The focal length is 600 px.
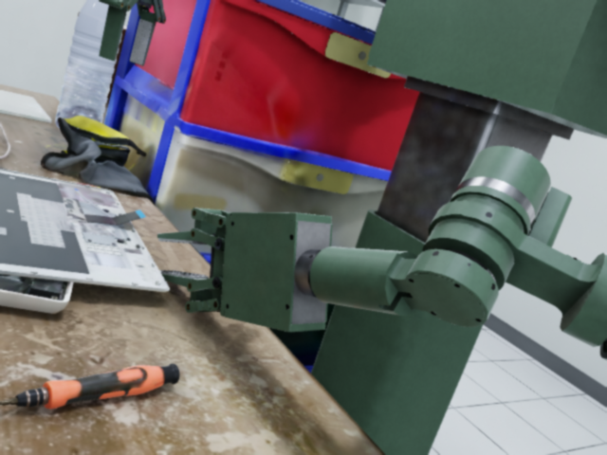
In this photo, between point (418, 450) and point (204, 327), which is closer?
point (204, 327)

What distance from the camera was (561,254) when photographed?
367mm

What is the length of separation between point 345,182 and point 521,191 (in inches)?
27.81

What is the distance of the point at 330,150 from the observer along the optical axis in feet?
3.53

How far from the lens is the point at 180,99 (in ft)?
3.05

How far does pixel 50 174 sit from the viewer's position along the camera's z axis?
0.88 m

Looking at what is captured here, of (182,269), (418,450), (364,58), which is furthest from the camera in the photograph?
(364,58)

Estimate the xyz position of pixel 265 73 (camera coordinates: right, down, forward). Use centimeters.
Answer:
(-6.1, -24.4, 94.2)

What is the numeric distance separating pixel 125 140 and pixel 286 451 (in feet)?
2.40

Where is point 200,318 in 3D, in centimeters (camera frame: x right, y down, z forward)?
(-10.1, 8.9, 58.5)

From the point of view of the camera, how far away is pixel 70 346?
1.532 ft

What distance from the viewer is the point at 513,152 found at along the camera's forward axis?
0.40 metres

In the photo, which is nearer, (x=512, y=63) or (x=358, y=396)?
(x=512, y=63)

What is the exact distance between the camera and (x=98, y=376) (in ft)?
1.34

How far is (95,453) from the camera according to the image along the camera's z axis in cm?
36.5

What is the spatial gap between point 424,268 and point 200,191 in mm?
662

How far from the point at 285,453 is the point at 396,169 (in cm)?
42.8

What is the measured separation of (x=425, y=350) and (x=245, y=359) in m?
0.28

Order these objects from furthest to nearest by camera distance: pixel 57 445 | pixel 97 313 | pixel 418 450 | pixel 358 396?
pixel 418 450, pixel 358 396, pixel 97 313, pixel 57 445

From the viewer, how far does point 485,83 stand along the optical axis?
2.073ft

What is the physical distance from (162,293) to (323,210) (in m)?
0.55

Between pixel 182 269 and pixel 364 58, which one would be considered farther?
pixel 364 58

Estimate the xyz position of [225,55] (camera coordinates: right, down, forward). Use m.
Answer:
(-0.118, -0.260, 0.899)
